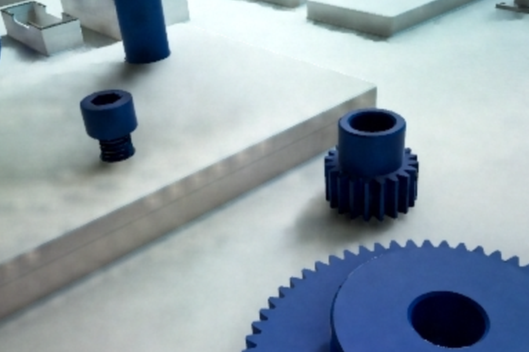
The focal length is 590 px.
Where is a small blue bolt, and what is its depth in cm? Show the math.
Location: (109, 115)
Edges: (104, 91), (118, 161)
Apparent size = sqrt((118 - 104)^2 + (161 - 91)^2) = 71 px
True size: about 1.8 cm
Depth = focal length * true size / apparent size = 590 * 1.8 / 71 = 15.0 cm
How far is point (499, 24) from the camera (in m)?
0.24
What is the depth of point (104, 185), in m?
0.14
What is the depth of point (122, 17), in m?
0.20
